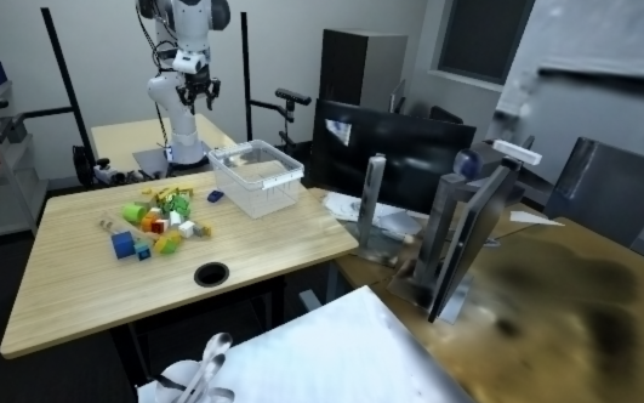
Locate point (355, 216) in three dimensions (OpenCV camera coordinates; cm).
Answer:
(14.3, 6.5, 147.1)

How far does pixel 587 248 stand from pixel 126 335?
71.24 inches

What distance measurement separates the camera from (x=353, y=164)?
1202 mm

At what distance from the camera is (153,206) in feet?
3.542

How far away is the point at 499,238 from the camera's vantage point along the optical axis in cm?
144.5

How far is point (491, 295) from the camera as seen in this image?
3.780ft

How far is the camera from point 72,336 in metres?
0.702

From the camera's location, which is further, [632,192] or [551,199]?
[551,199]

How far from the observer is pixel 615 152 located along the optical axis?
4.939 ft

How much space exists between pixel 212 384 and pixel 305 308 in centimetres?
144.4

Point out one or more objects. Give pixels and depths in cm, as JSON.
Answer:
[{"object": "desk monitor", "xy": [343, 157], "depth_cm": 120.2}, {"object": "spoon", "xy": [212, 370], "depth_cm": 44.7}, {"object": "blue block", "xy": [126, 247], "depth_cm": 90.0}, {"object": "clear plastic storage box", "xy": [251, 172], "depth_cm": 136.8}]

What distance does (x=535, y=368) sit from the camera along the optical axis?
94.0cm

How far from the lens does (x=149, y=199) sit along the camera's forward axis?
3.548 ft

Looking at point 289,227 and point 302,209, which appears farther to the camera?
point 302,209

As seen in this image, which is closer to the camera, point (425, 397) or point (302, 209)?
point (425, 397)

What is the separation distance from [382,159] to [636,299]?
0.970 metres

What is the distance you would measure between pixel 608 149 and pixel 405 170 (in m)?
1.032

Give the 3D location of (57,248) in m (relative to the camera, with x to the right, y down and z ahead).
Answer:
(-0.781, 0.138, 0.919)
